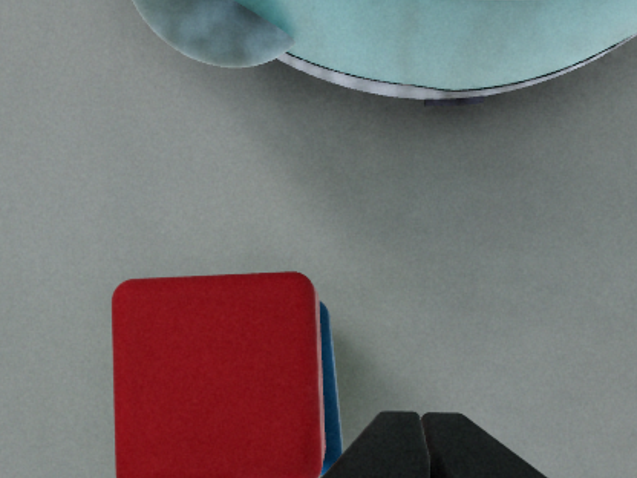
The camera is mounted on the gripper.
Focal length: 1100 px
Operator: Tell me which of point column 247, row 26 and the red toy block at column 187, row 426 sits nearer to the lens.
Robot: the red toy block at column 187, row 426
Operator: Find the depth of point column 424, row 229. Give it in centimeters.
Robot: roughly 21.4 centimeters
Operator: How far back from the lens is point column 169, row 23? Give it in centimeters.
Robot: roughly 16.4 centimeters
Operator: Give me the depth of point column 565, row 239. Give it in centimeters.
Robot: roughly 21.3 centimeters
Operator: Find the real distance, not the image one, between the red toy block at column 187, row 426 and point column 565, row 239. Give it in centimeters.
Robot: roughly 10.5 centimeters
